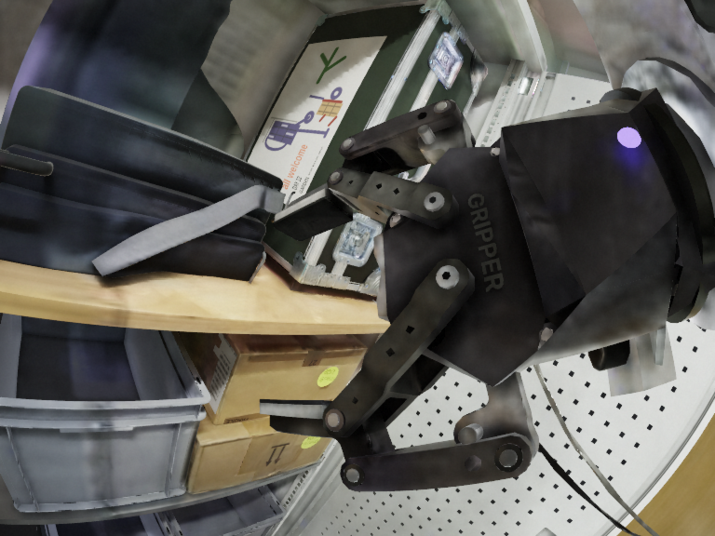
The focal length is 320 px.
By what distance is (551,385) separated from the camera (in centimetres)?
49.5

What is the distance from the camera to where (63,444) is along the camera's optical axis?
0.292 metres

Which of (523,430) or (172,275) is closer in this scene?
(523,430)

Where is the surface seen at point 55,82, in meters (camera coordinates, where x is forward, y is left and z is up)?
(0.355, 0.587, 0.361)

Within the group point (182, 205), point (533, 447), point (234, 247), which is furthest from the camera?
point (234, 247)

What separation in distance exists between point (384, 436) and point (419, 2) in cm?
75.4

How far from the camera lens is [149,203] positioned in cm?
37.5

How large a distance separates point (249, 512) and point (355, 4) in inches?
71.62

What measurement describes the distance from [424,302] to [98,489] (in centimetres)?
69.6

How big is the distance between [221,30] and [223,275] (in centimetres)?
70.1

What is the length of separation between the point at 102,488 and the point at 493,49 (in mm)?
1315

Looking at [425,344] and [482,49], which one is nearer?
[425,344]

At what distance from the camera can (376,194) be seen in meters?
0.115

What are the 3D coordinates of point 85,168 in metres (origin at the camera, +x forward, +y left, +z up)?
(0.296, 0.347, 0.126)

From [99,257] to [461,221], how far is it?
393 millimetres

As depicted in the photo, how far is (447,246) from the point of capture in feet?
0.322

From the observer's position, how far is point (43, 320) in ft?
2.025

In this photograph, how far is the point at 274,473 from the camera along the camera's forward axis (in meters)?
0.702

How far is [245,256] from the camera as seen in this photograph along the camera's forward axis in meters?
0.507

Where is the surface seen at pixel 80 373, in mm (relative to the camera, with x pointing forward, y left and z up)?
(626, 761, -290)

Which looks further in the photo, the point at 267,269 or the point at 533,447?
the point at 267,269

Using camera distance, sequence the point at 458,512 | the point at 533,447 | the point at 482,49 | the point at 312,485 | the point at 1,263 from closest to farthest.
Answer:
the point at 533,447 → the point at 1,263 → the point at 458,512 → the point at 482,49 → the point at 312,485

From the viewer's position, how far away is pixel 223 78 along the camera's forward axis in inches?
29.48
